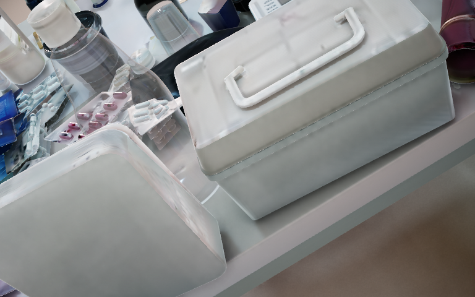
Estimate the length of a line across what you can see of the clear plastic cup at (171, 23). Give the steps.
True size ≈ 4.2 cm
Opposite edges: (155, 34), (184, 16)
Size in the image = √((184 − 155)² + (34 − 16)²) = 34 px
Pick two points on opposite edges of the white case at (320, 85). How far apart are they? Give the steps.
True size ≈ 20.5 cm
Opposite edges: (195, 150), (434, 28)
Size in the image = √((434 − 195)² + (150 − 28)²) = 268 px
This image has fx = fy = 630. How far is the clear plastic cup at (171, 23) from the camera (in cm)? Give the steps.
Distance from the camera = focal length × true size / size in the image = 630 × 4.2 / 34 = 77.8 cm
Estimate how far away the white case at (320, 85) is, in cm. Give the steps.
Distance from the camera = focal length × true size / size in the image = 630 × 20.5 / 268 = 48.2 cm
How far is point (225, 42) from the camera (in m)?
0.58
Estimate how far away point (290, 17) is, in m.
0.56
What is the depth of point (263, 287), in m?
1.44
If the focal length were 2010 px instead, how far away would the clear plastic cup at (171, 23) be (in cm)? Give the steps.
Distance from the camera = focal length × true size / size in the image = 2010 × 4.2 / 34 = 248.3 cm
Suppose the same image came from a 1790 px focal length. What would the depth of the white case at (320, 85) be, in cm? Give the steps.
Distance from the camera = focal length × true size / size in the image = 1790 × 20.5 / 268 = 136.9 cm
